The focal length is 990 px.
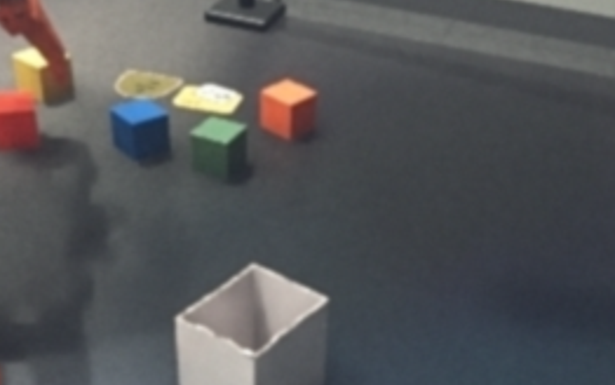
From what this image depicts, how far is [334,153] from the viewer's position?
74.6 centimetres

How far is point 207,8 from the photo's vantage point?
38.47 inches

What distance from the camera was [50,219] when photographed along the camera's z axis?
659 mm

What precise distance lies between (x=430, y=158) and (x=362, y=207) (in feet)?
0.298

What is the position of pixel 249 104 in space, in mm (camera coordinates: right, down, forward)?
(-44, -69, 809)

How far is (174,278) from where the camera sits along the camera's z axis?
0.608 metres

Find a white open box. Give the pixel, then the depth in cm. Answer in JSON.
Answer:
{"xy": [233, 381], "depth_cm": 47.8}

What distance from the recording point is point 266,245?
64.1 centimetres

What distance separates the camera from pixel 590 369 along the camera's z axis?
1.781ft

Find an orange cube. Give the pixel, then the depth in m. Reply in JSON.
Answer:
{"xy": [292, 106], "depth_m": 0.748}

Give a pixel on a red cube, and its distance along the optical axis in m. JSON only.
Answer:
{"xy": [5, 118], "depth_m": 0.720}

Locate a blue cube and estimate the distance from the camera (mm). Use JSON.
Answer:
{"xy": [130, 137], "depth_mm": 718}

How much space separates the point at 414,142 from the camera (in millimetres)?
767

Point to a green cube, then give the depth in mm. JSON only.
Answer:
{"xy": [221, 153], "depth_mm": 698}

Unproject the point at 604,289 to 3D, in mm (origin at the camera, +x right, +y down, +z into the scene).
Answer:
(187, 61, 609)

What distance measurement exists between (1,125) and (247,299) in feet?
0.922

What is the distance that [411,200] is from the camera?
693 millimetres
